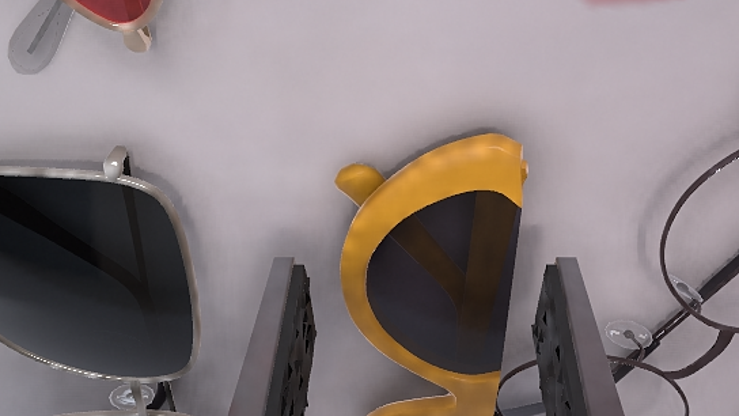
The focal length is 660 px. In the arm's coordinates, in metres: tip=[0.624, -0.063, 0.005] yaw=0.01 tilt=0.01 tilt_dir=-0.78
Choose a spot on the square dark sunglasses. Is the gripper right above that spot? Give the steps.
Square dark sunglasses: pixel (22, 253)
Spot straight below the gripper: (424, 280)
Offset right in the image: about -0.084 m
Offset up in the image: about 0.008 m
Image right, in the arm's axes = (cos(yaw), sin(yaw)) = (cos(0.01), sin(0.01)) = (1.000, 0.010)
Image up, in the arm's axes = (-sin(yaw), cos(yaw)) = (-0.010, 1.000)
Move = offset right * image right + offset up * image up = -0.084 * (1.000, 0.010) + 0.008 * (-0.010, 1.000) = (-0.084, 0.007) m
Goal = tip + move = (0.624, -0.063) + (-0.084, 0.007) = (0.540, -0.056) m
Distance to move = sqrt((-0.084)^2 + 0.007^2) = 0.084 m
Lined up (within 0.02 m)? 0.084 >= 0.02, so no
